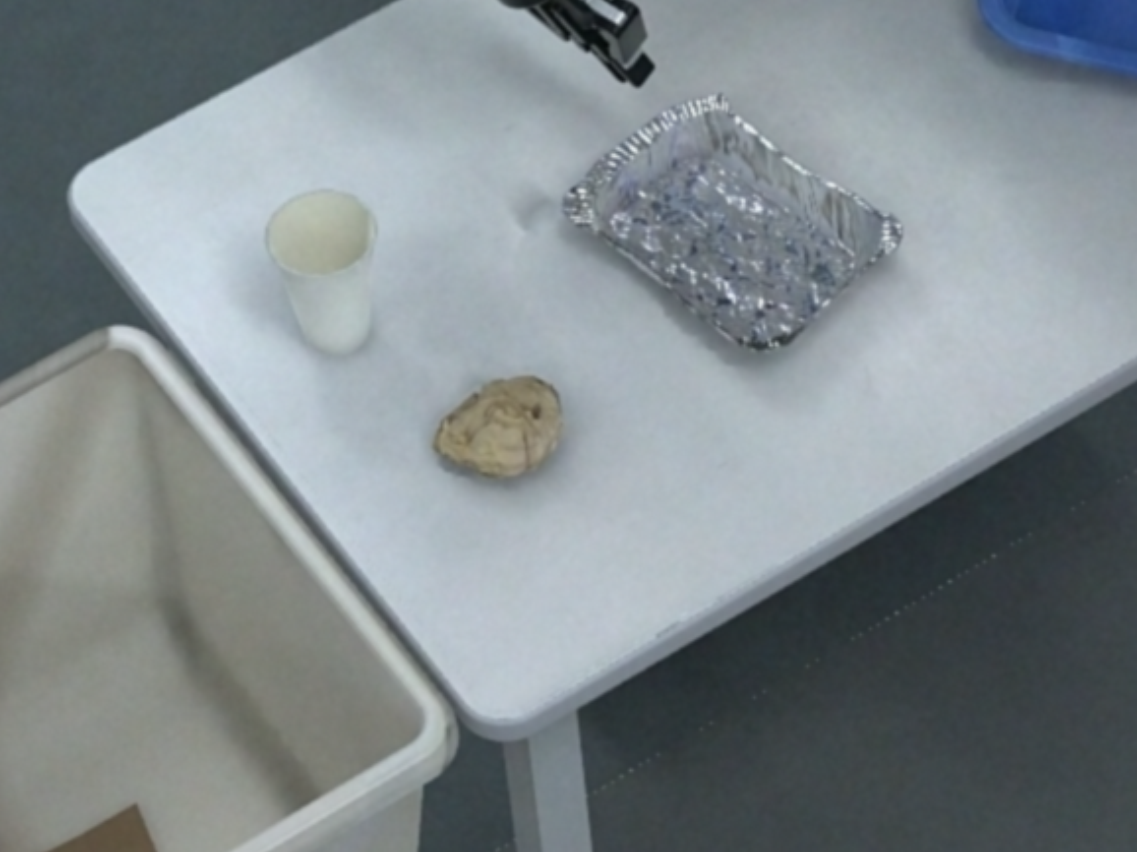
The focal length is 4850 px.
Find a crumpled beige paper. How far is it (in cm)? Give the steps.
Position in the image: (477, 427)
Edges: (462, 466), (554, 388)
Apparent span = √((554 - 462)² + (466 - 388)²) = 121 px
Physical span ≈ 8.6 cm
Distance from the camera = focal length · physical span / apparent span = 4850 · 8.6 / 121 = 344.7 cm
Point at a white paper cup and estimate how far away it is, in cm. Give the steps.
Position in the image: (339, 248)
Edges: (279, 272), (371, 272)
Apparent span = 371 - 279 = 92 px
Physical span ≈ 6.4 cm
Distance from the camera = focal length · physical span / apparent span = 4850 · 6.4 / 92 = 337.4 cm
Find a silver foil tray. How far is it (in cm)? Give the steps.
Position in the image: (715, 225)
Edges: (625, 139), (837, 297)
Apparent span = √((837 - 625)² + (297 - 139)²) = 264 px
Physical span ≈ 19.4 cm
Distance from the camera = focal length · physical span / apparent span = 4850 · 19.4 / 264 = 356.4 cm
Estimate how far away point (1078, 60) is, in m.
3.502
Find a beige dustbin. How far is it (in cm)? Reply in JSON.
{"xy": [30, 565], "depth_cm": 355.6}
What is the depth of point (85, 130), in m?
4.589
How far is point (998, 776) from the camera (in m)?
4.068
